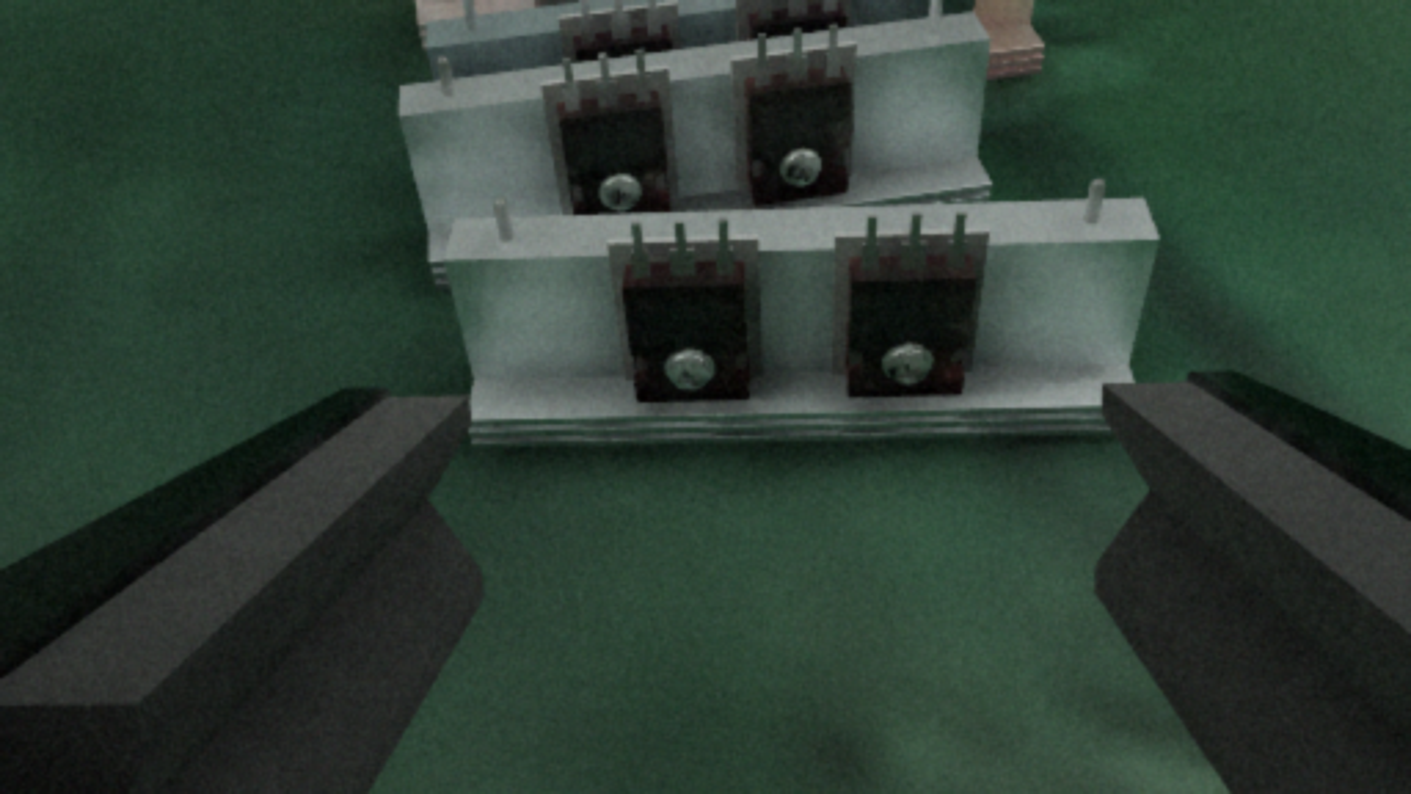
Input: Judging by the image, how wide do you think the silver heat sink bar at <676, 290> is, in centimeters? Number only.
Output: 3.2
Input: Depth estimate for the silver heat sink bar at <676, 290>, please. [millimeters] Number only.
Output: 163
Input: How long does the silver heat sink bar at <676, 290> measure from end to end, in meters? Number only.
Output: 0.093
